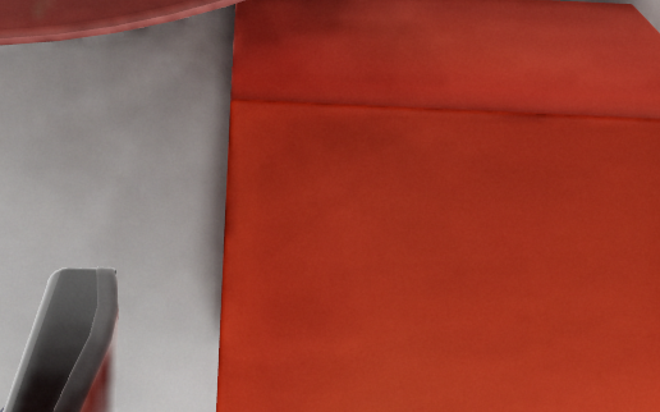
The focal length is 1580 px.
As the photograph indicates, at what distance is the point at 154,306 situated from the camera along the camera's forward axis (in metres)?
0.23

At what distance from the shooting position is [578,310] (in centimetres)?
17.4

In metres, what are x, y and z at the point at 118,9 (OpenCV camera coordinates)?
(-0.020, -0.019, 0.149)

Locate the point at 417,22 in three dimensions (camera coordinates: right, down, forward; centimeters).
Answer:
(1.1, -2.3, 19.9)

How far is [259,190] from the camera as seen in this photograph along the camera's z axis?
167mm

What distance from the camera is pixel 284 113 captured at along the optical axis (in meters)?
0.16

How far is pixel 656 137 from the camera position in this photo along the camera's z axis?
167 millimetres

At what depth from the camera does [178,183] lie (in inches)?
8.79

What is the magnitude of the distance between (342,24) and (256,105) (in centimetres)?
3.5

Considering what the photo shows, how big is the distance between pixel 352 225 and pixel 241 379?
0.071 ft

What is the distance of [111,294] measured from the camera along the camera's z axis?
147 millimetres

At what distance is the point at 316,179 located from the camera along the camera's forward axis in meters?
0.17

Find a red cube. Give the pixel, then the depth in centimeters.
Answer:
(395,352), 17.5 centimeters
